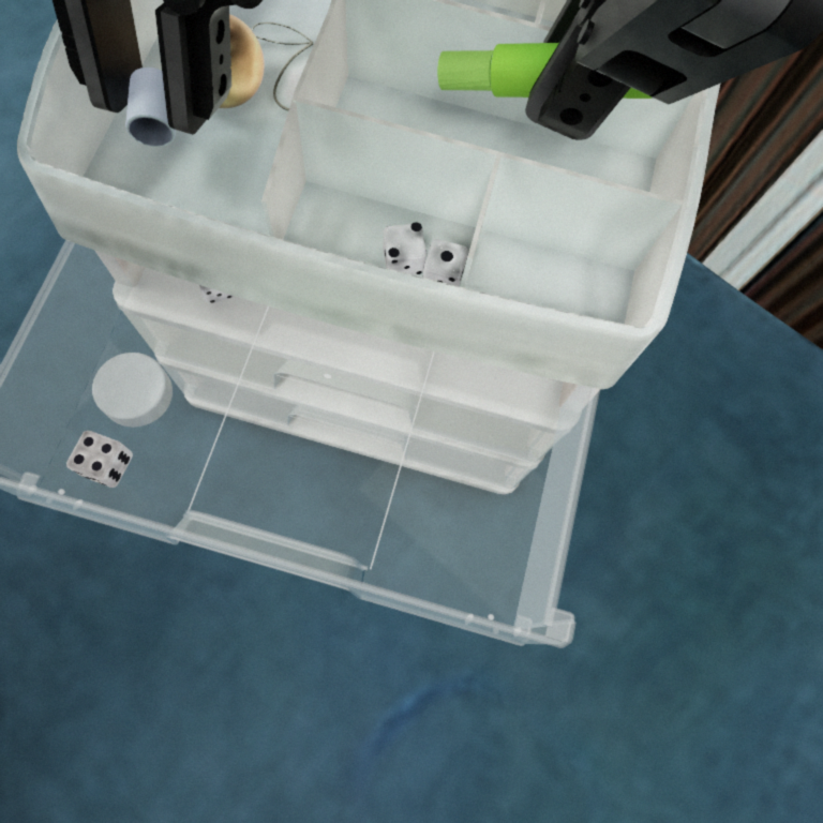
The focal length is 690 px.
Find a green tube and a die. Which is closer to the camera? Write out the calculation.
Green tube: pixel (513, 69), depth ≈ 20.4 cm
Die: pixel (103, 466), depth ≈ 25.8 cm
Compare the depths: 20.4 < 25.8
Closer to the camera: green tube
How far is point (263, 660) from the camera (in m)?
0.379
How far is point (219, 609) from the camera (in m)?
0.386
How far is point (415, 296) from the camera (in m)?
0.216
